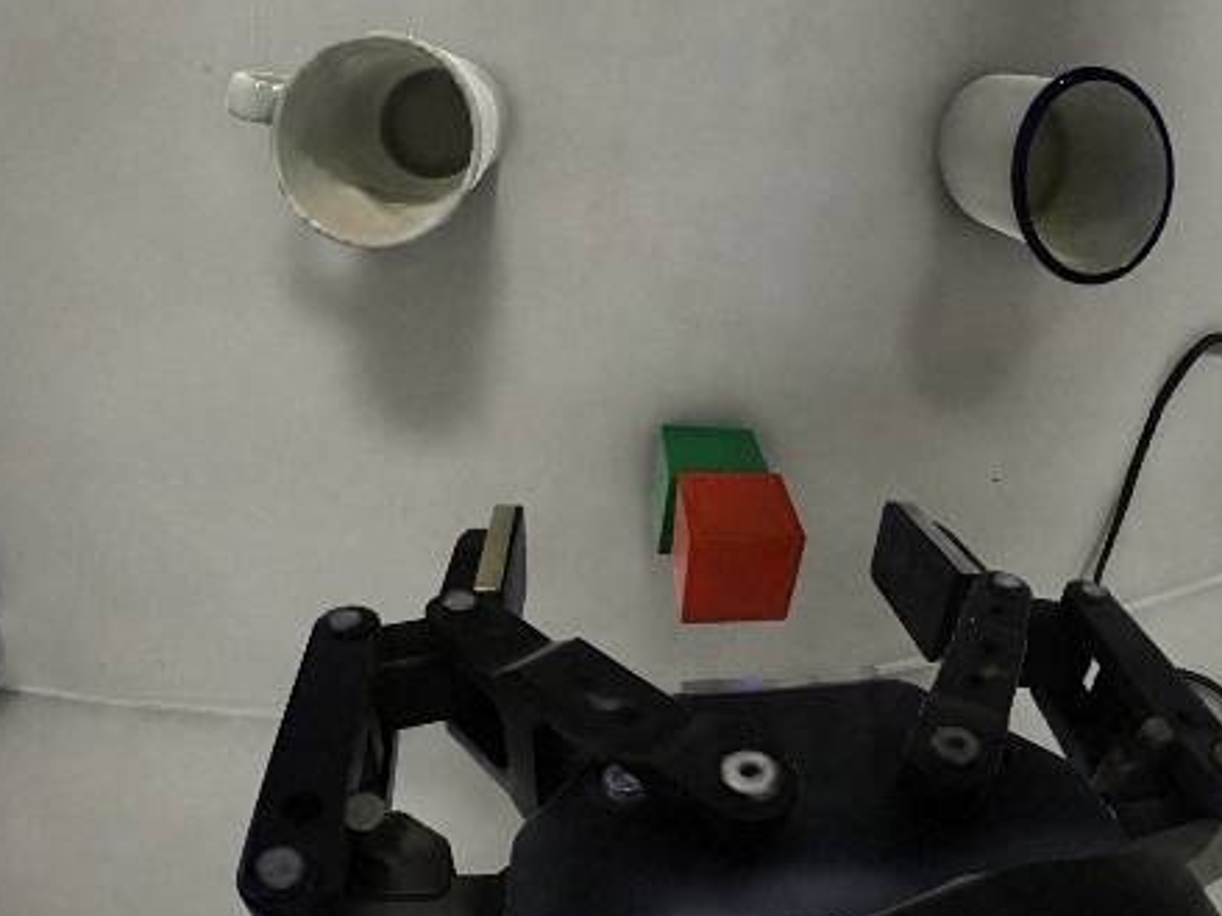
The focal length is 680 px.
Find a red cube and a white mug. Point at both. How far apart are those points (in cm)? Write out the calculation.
Red cube: pixel (741, 524), depth: about 27.5 cm
White mug: pixel (357, 115), depth: about 24.2 cm
Difference in the image plane: about 22.9 cm
Depth difference = 27.5 - 24.2 = 3.3 cm
Distance = sqrt(difference in the image plane^2 + depth difference^2) = sqrt(22.9^2 + 3.3^2) = 23.1 cm
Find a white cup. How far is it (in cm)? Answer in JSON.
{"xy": [1006, 162], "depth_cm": 21.9}
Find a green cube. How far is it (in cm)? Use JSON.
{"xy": [711, 458], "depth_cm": 32.6}
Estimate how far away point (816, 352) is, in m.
0.333
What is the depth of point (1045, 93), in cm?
18.9
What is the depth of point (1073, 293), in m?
0.308
